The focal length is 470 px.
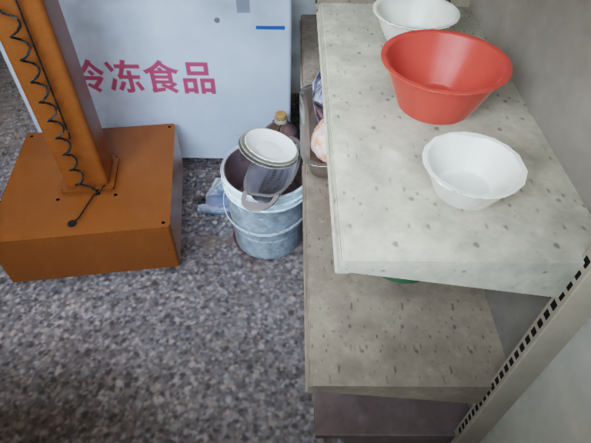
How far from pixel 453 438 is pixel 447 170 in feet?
2.541

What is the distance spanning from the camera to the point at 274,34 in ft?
5.455

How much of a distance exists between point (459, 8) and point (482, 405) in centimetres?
100.0

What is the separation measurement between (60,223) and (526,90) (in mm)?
1363

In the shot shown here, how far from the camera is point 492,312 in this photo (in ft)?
3.638

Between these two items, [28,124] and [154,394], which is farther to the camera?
[28,124]

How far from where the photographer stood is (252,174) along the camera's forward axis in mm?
1508

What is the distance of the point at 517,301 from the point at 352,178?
1.570 ft

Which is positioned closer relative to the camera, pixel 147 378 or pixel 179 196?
pixel 147 378

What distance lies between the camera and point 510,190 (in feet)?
2.295

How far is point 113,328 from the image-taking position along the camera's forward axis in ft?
5.076

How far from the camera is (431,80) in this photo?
995 mm

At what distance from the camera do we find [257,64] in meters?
1.744

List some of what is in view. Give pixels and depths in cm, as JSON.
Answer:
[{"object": "dish", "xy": [269, 146], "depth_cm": 156.6}]

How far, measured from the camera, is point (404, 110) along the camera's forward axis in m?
0.920

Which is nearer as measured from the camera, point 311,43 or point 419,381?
point 419,381

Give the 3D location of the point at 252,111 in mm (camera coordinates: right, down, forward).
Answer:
(-170, -438, 1895)

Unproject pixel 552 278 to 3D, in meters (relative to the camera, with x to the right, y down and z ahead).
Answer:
(0.386, 0.086, 0.713)
